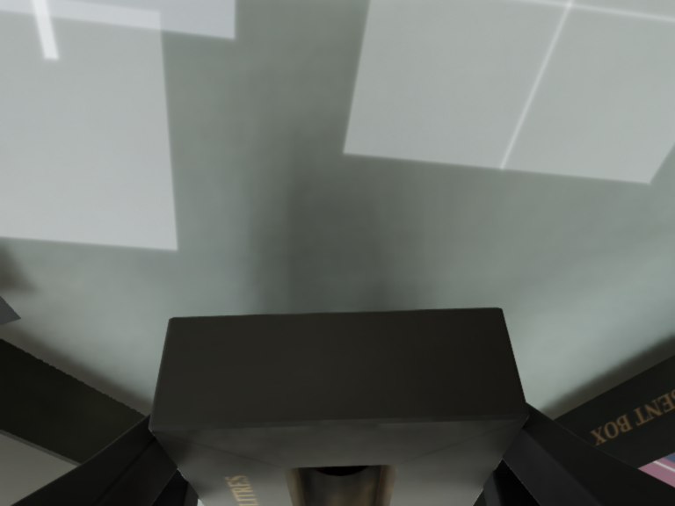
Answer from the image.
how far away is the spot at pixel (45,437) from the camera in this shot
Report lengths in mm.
127 millimeters
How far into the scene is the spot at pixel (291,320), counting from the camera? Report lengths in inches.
3.8 inches
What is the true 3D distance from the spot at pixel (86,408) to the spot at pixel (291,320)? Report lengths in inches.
3.0 inches
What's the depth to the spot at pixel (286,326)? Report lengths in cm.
9.5 centimeters
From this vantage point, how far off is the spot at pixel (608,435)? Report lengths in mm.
147 millimeters
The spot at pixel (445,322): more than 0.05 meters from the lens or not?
yes
